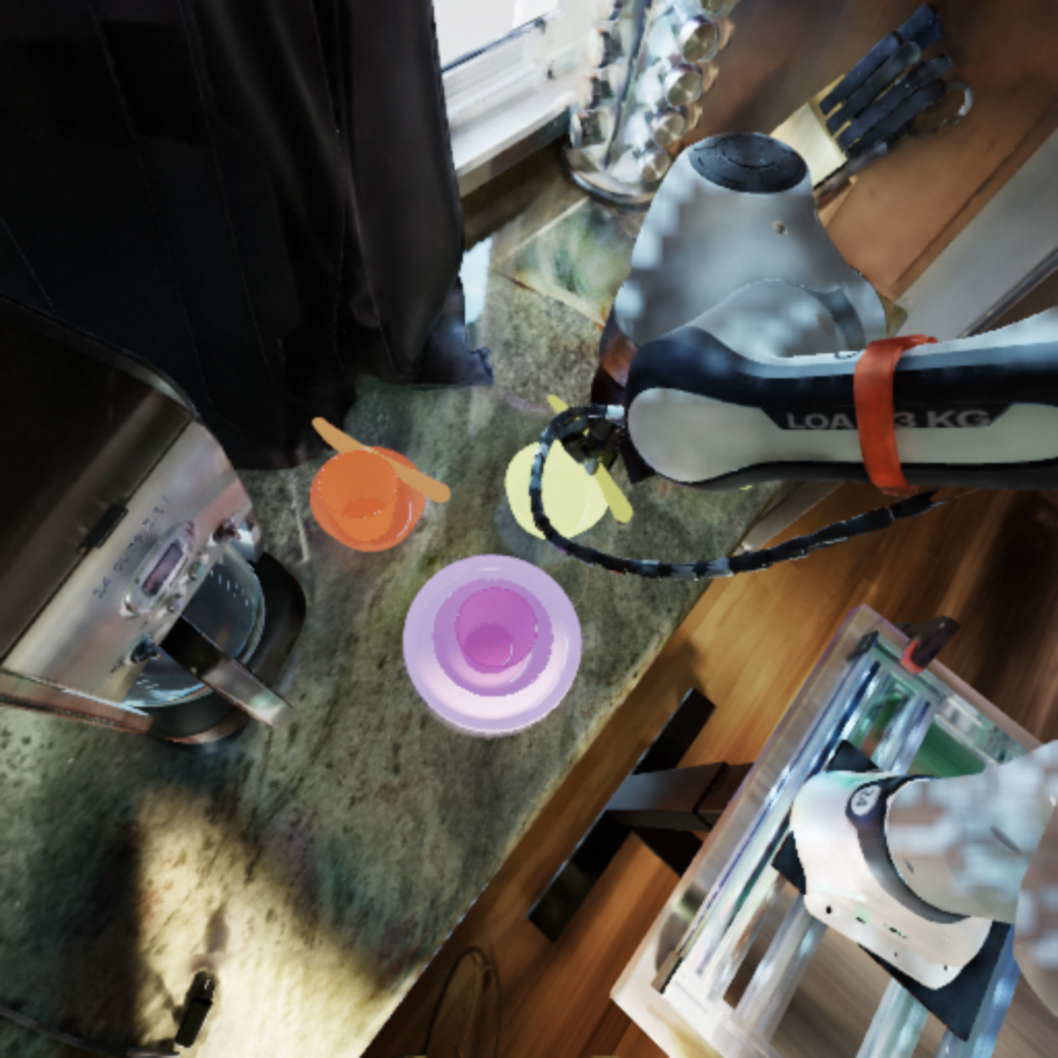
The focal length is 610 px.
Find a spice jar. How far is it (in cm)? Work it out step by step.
Pixel: (598, 91)
Edges: (577, 90), (619, 90)
Size in the image = 619 - 577 = 42 px
Real size ≈ 6.1 cm
Depth = focal length · real size / size in the image = 610 · 6.1 / 42 = 88.6 cm
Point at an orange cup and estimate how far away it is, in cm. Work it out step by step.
Pixel: (356, 484)
Edges: (338, 456), (388, 530)
Size in the image = √((388 - 338)² + (530 - 456)²) = 89 px
Real size ≈ 9.2 cm
Depth = focal length · real size / size in the image = 610 · 9.2 / 89 = 63.1 cm
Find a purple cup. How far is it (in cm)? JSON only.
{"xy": [492, 647], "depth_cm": 64.2}
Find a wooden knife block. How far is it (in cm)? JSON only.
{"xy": [844, 131], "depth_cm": 77.9}
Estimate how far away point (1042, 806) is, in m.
0.46
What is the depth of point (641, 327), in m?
0.44
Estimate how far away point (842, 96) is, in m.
0.76
